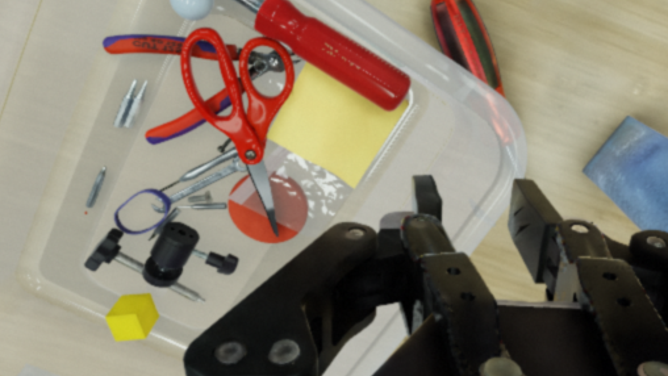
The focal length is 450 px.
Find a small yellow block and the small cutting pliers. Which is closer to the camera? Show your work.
Small yellow block: at (125, 316), depth ≈ 37.1 cm
Small cutting pliers: at (149, 46), depth ≈ 30.3 cm
Comparison: 30.3 < 37.1
Closer: small cutting pliers
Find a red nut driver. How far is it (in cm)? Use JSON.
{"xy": [288, 32], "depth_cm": 28.5}
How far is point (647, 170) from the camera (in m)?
0.284
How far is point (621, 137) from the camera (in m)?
0.325
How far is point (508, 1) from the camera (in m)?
0.304
